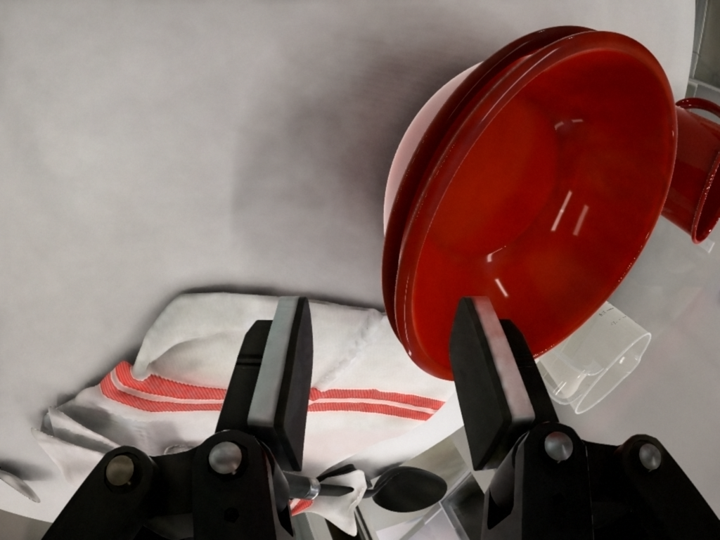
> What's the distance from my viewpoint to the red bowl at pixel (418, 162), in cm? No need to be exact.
around 9 centimeters
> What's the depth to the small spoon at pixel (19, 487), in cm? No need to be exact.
around 16 centimeters
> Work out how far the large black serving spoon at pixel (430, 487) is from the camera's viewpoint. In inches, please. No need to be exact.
around 15 inches
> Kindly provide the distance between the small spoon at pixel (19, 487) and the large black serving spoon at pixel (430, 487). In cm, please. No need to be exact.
around 43 centimeters
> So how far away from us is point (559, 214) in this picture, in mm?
around 186 millimeters
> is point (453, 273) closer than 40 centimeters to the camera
yes
